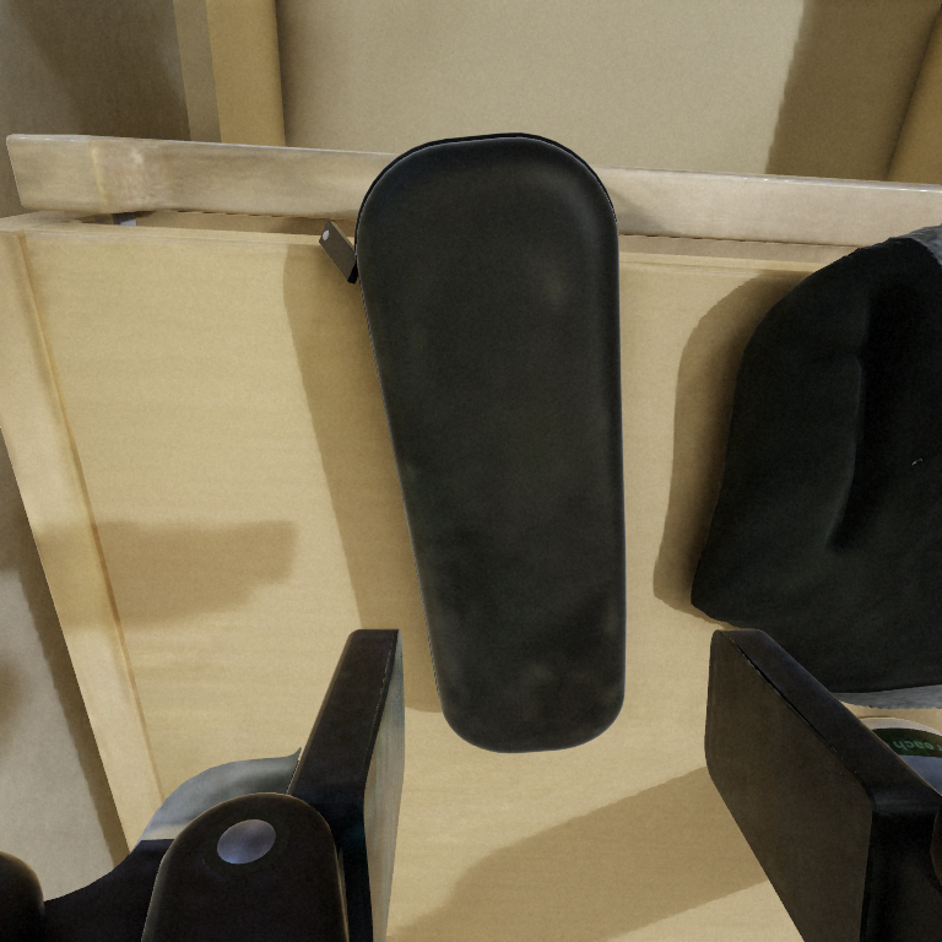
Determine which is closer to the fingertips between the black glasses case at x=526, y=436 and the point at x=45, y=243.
the black glasses case
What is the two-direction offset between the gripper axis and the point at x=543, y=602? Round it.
right by 1 cm and down by 2 cm
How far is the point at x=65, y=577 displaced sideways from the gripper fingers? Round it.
left by 15 cm
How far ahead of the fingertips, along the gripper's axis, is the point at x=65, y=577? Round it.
12 cm
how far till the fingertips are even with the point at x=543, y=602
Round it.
8 cm
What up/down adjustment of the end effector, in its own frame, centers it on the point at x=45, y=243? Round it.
up by 8 cm
